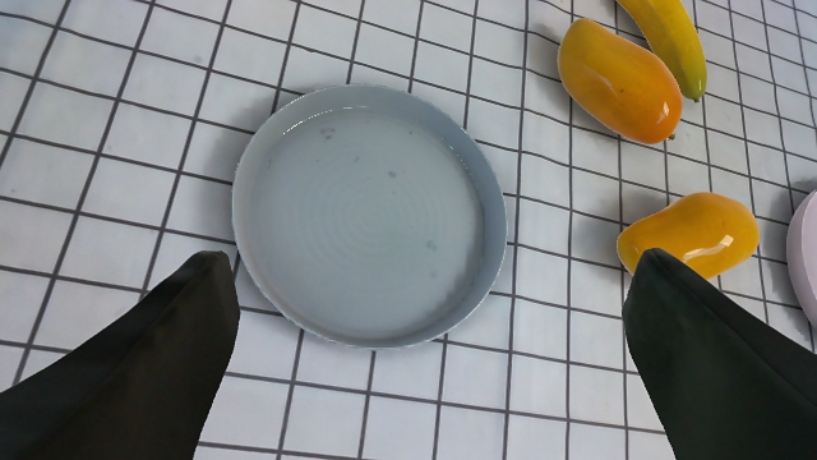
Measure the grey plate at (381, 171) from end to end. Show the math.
True size ≈ 18.7 cm
Edges: (269, 117), (468, 316)
Apparent size = √((468 − 269)² + (316 − 117)²) = 281 px
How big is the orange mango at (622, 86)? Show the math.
True size ≈ 11.0 cm
Edges: (557, 51), (680, 117)
Apparent size = √((680 − 557)² + (117 − 51)²) = 140 px
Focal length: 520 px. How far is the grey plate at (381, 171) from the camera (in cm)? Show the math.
Depth = focal length × true size / apparent size = 520 × 18.7 / 281 = 34.6 cm
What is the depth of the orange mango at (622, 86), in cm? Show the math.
Depth = focal length × true size / apparent size = 520 × 11.0 / 140 = 40.9 cm
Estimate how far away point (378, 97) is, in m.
0.38
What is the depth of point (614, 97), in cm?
41.0
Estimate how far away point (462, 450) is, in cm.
33.5
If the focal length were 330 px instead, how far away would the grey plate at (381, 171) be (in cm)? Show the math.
Depth = focal length × true size / apparent size = 330 × 18.7 / 281 = 22.0 cm
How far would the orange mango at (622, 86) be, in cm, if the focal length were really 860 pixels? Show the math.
Depth = focal length × true size / apparent size = 860 × 11.0 / 140 = 67.6 cm
